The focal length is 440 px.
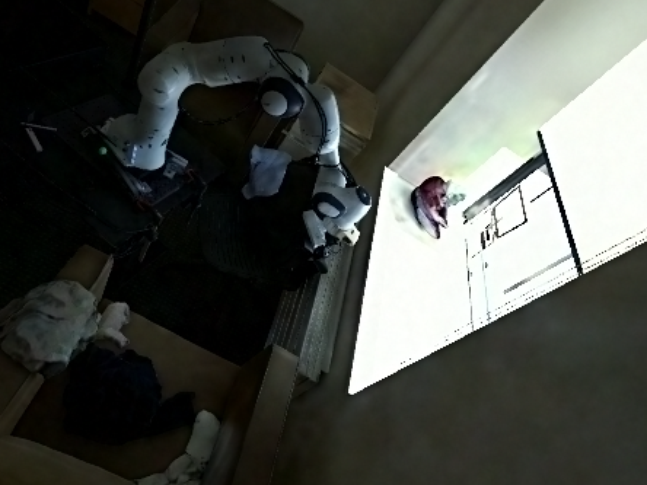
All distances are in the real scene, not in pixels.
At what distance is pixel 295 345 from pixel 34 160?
3.564 feet

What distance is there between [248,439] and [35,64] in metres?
1.37

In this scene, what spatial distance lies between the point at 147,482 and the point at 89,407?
275mm

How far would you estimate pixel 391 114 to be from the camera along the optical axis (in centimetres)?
275.2

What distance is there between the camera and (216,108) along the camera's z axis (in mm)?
2337

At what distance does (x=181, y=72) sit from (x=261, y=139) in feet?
3.97

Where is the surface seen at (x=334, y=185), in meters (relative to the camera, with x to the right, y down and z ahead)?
(0.016, -0.178, 1.379)

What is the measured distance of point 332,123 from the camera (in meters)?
1.18

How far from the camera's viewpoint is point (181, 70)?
1131 mm

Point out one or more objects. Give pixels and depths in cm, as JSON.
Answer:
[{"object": "white cloth", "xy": [203, 433], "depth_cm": 132.8}, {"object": "navy cloth", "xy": [102, 383], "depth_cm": 119.3}, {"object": "light blue shirt", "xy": [264, 169], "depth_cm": 187.1}, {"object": "black office chair", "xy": [252, 257], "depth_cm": 188.0}]

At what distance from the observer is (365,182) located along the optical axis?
8.099 feet

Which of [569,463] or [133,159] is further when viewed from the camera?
[133,159]

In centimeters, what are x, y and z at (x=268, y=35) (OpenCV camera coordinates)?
(-34.7, -119.7, 250.5)

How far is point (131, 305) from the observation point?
190.1 cm

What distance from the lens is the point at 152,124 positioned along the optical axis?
1.24 m

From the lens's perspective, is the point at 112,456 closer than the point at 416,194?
Yes

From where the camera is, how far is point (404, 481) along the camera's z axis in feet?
3.20

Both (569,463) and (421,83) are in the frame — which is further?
(421,83)
